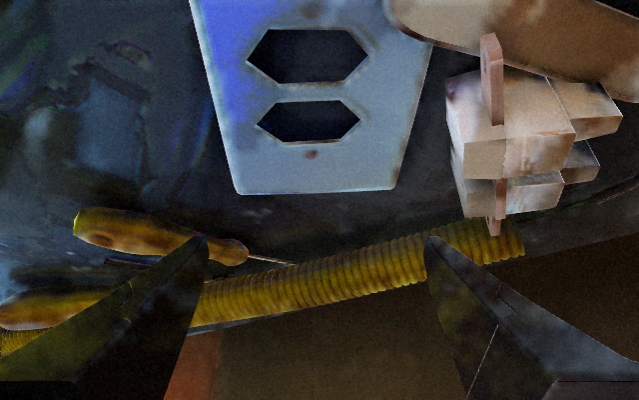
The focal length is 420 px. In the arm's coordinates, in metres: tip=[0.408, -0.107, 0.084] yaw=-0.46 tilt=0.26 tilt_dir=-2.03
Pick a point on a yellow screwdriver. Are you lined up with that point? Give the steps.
Yellow screwdriver: pixel (115, 224)
Where the gripper would land: (316, 171)
Gap right in the picture ≈ -0.095 m
Gap up in the picture ≈ -0.031 m
Picture right, in the arm's axes = (cos(yaw), sin(yaw)) = (cos(-0.46), sin(-0.46)) = (0.896, -0.444)
Picture up, in the arm's axes = (-sin(yaw), cos(yaw)) = (0.444, 0.896)
Move = gap right * picture right + gap up * picture up = -0.095 * (0.896, -0.444) + (-0.031) * (0.444, 0.896) = (-0.099, 0.014) m
Goal = tip + move = (0.408, -0.107) + (-0.099, 0.014) = (0.309, -0.093) m
Length of the move = sqrt((-0.099)^2 + 0.014^2) = 0.100 m
Lined up (within 0.02 m)? 0.100 >= 0.02, so no
